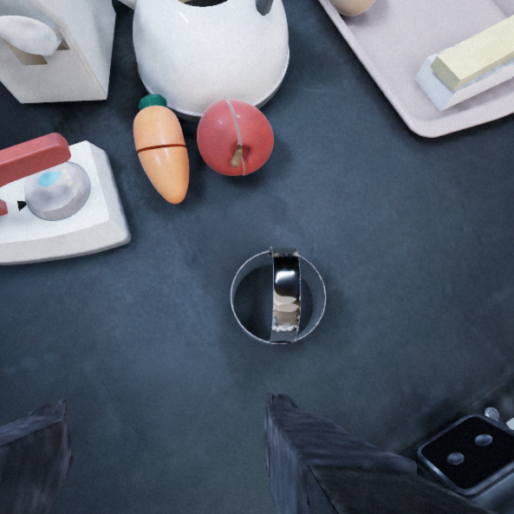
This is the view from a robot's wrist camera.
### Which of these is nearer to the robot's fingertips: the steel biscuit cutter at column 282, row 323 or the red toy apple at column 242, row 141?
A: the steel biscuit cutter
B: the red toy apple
A

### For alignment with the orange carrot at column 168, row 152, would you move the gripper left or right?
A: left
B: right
A

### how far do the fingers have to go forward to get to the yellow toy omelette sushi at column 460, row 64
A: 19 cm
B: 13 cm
A

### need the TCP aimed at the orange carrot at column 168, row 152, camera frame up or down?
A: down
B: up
B

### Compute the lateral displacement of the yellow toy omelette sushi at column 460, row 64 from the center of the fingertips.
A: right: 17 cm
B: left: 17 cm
A

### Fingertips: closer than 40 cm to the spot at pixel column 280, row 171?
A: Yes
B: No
A

